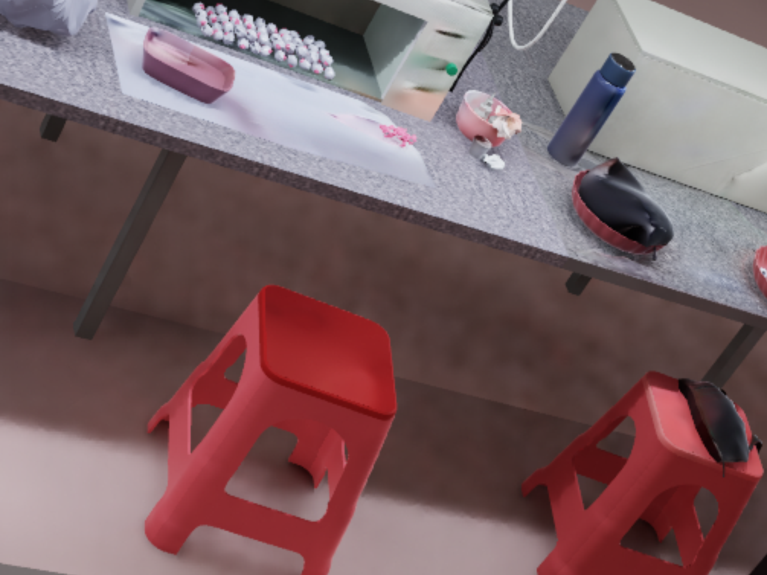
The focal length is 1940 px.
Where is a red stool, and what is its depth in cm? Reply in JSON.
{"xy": [346, 382], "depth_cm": 380.7}
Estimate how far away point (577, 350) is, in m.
5.33
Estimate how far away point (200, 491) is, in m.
3.83
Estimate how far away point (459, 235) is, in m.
3.98
